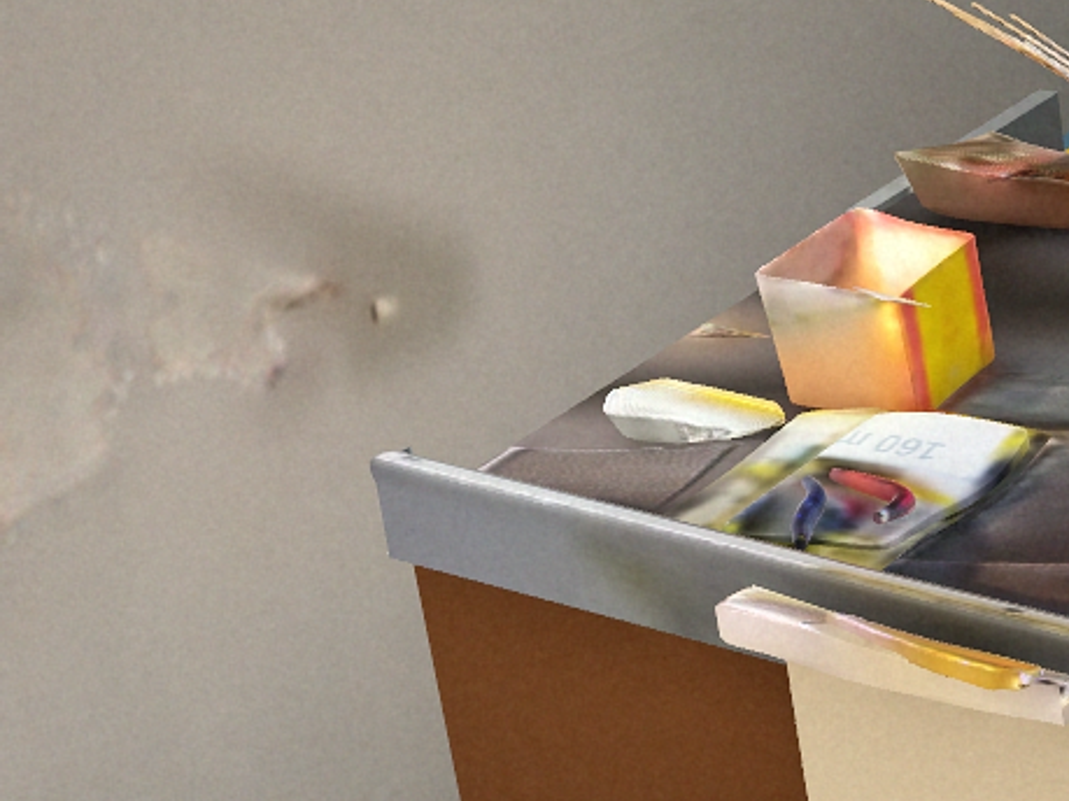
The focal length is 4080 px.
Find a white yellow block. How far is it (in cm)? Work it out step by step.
Pixel: (690, 420)
Edge pixels: (605, 412), (781, 412)
Size in pixels = 781 − 605 = 176 px
Actual size ≈ 11.3 cm
Depth = focal length × actual size ÷ size in pixels = 4080 × 11.3 ÷ 176 = 262.0 cm
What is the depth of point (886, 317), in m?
2.57
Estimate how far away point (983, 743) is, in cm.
229.1
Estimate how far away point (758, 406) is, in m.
2.63
